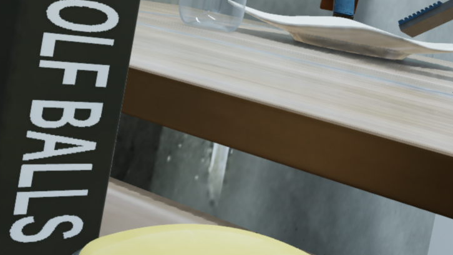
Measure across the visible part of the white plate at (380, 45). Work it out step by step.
True span ≈ 17.7 cm
Edge pixels: (254, 16), (439, 53)
Span in the image = √((439 − 254)² + (53 − 16)²) = 189 px
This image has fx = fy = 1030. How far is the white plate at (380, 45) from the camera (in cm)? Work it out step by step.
Depth = focal length × true span ÷ span in the image = 1030 × 17.7 ÷ 189 = 96.5 cm
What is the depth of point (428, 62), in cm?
107.0
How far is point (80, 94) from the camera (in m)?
0.325
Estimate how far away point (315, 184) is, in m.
1.798
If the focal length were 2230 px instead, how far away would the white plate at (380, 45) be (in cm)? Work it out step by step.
Depth = focal length × true span ÷ span in the image = 2230 × 17.7 ÷ 189 = 208.8 cm
